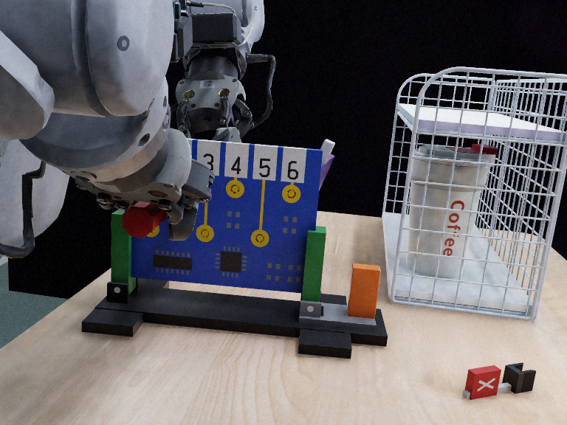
depth of the red block at pixel 479,381
Round it. Tell me briefly.
The camera is separated from the red block at pixel 479,381 by 45 centimetres.
Which lies at a shorter distance from the camera: pixel 21,26 or pixel 311,246? Tell me briefly.
Looking at pixel 21,26 and pixel 311,246, the camera sits closer to pixel 21,26.
What distance is the holder at pixel 344,324 from the camera at? Round it. Tell me briefly.
The distance from the camera to the holder at pixel 344,324 is 53 centimetres.
